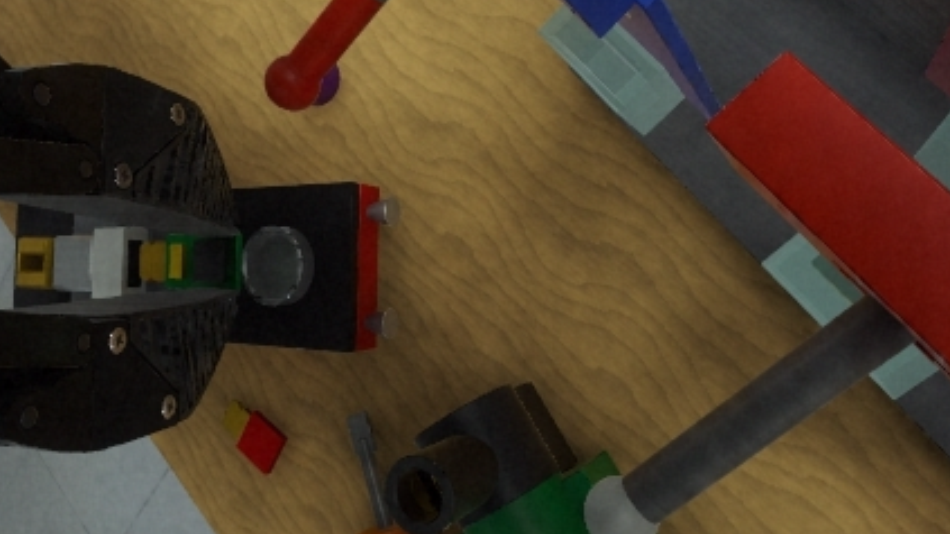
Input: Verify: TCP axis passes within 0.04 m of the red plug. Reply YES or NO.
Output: NO
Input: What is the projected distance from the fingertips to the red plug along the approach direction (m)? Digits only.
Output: 0.051
